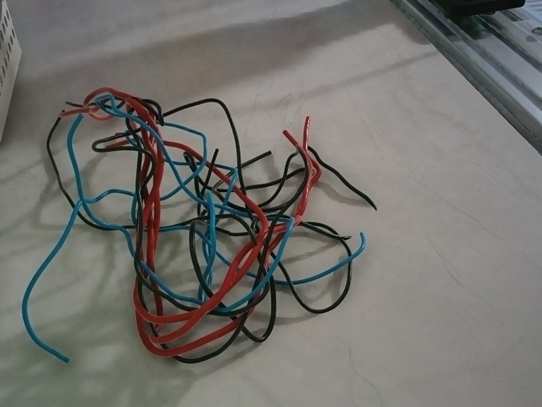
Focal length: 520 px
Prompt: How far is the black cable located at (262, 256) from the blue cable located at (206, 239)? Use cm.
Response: 4.6

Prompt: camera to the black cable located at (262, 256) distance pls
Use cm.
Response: 22.5

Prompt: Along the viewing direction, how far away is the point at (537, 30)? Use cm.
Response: 44.3

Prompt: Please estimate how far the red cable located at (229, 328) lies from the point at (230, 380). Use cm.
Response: 2.2

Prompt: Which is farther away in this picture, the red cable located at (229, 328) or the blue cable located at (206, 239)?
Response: blue cable

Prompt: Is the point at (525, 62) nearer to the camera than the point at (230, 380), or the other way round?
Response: point at (230, 380)

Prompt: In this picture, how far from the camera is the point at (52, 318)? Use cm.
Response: 24.9

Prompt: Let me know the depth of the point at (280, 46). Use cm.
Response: 45.8

